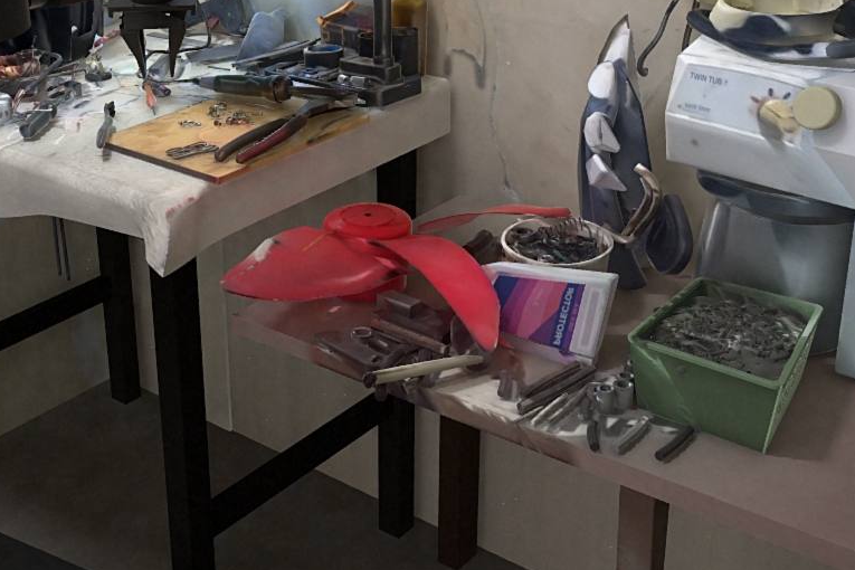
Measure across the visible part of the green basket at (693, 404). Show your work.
Actual span ≈ 14.6 cm
Edge pixels: (636, 327), (798, 381)
Span in the image = √((798 − 636)² + (381 − 327)²) = 171 px
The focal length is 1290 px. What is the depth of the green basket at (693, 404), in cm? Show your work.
Depth = focal length × actual span / span in the image = 1290 × 14.6 / 171 = 110.1 cm
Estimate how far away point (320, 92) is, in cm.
148.5
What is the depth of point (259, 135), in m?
1.409
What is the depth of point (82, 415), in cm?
221.8
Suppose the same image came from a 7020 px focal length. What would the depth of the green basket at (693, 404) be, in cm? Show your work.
Depth = focal length × actual span / span in the image = 7020 × 14.6 / 171 = 599.4 cm
